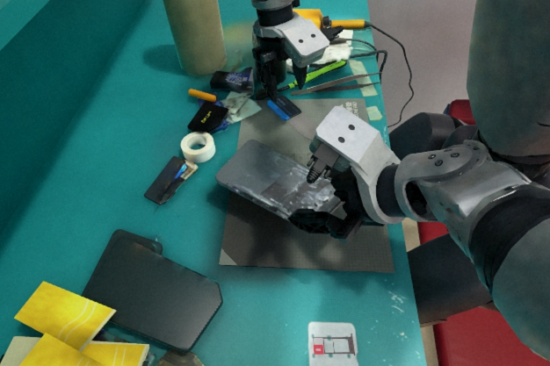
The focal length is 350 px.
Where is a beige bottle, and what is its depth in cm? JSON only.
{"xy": [189, 35], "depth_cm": 61.5}
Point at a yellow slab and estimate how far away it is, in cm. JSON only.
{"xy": [72, 319], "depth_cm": 37.0}
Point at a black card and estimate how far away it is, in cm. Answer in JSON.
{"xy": [212, 112], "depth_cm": 59.4}
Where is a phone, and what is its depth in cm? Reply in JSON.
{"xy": [181, 305], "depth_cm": 39.0}
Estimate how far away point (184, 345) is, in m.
0.363
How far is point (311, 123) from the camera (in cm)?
57.6
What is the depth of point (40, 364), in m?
0.340
